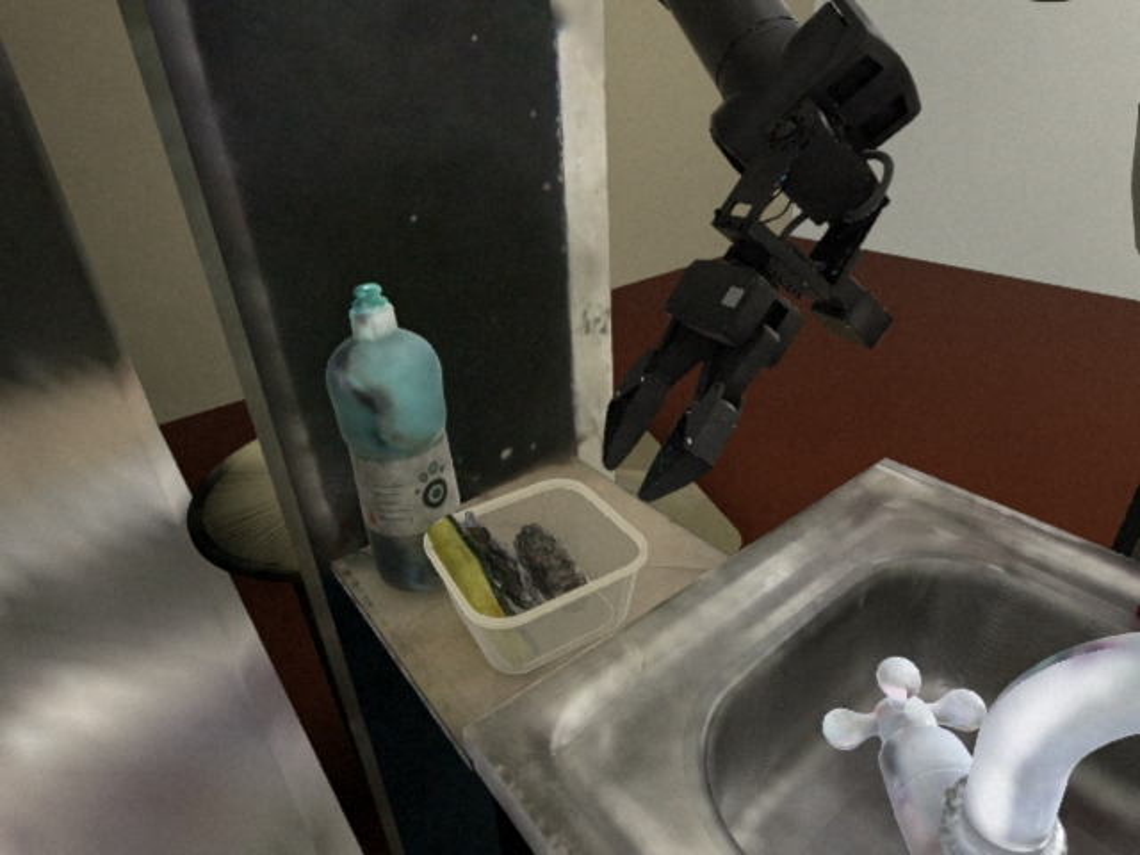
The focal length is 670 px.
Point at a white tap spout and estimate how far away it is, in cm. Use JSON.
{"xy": [1030, 770], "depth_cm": 15.3}
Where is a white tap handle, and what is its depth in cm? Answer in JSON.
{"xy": [900, 686], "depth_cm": 21.8}
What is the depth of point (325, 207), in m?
0.50
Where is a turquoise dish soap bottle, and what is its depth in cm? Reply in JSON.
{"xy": [389, 451], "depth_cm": 50.5}
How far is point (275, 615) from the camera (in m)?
1.71
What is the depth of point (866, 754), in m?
0.56
